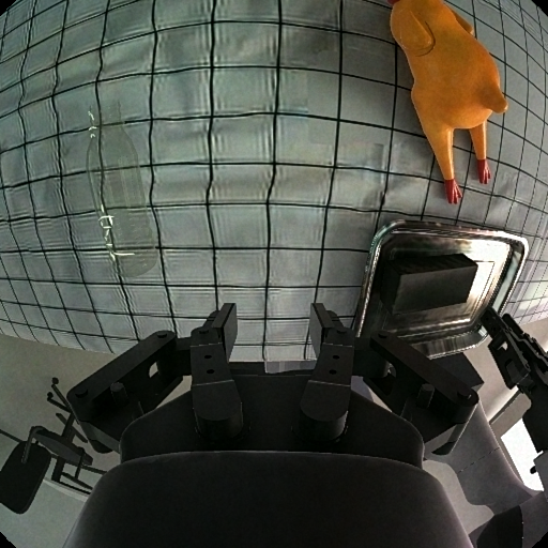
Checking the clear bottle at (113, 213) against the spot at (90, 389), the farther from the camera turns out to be the clear bottle at (113, 213).
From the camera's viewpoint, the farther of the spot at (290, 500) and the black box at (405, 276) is the black box at (405, 276).
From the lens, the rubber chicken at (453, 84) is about 107 mm away.
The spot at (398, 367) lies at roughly 87 mm from the camera.
